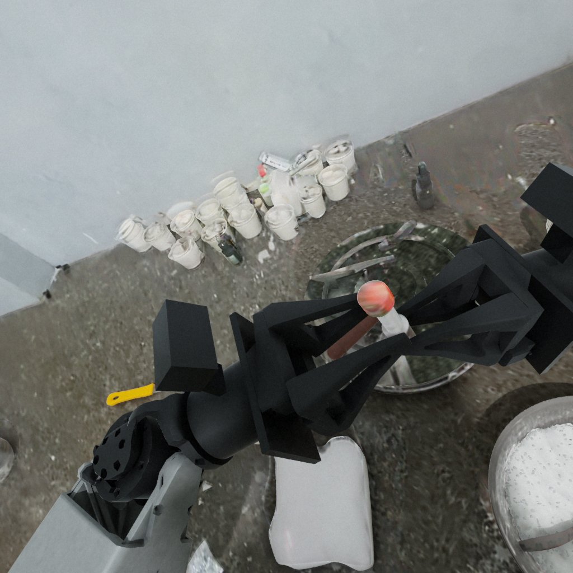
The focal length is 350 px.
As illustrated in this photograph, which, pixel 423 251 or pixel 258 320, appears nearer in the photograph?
pixel 258 320

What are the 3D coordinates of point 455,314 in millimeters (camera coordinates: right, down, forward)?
(140, 23, 293)

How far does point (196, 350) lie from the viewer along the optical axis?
0.581 ft

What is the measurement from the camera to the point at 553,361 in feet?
0.812

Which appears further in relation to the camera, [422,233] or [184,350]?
[422,233]

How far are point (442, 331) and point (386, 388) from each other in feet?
0.687

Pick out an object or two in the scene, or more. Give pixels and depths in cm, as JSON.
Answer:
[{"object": "white block", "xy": [304, 519], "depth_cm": 38.8}, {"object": "white cup", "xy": [337, 175], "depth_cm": 63.7}, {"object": "tube", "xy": [367, 299], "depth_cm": 21.2}]

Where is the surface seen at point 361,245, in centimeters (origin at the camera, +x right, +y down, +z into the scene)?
(10.8, -5.9, 50.9)

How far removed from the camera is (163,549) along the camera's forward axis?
0.241 m

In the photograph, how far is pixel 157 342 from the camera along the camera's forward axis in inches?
7.34

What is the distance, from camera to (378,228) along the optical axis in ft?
1.736

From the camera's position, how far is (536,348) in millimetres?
258

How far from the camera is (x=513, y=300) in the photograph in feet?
0.759

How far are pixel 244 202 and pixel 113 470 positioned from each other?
0.564 meters

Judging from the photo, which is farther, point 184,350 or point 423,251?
point 423,251

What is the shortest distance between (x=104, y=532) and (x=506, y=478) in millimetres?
348

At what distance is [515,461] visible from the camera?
339 mm

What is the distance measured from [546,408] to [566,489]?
0.237ft
